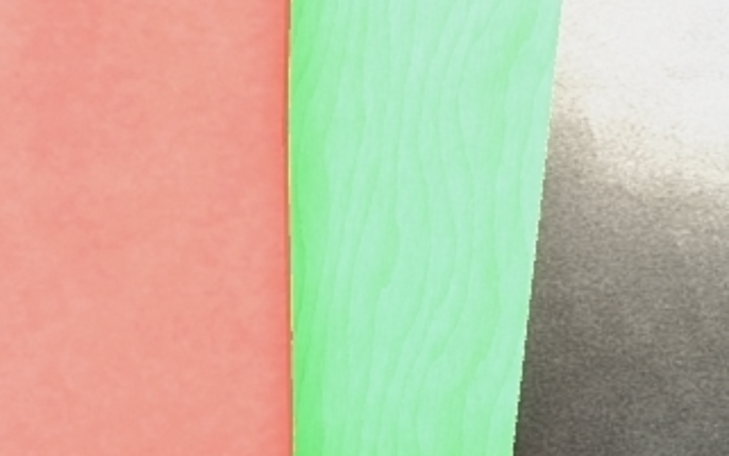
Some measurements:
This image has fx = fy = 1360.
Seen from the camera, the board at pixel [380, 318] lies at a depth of 0.271 meters.
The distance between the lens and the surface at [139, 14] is 0.259 meters.
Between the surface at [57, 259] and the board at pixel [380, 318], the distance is 0.064 meters.
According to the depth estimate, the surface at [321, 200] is 0.269 meters from the camera.
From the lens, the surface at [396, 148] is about 0.269 meters away.
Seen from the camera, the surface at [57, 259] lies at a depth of 0.261 meters.
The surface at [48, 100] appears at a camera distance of 0.259 meters.
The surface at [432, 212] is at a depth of 0.271 meters.
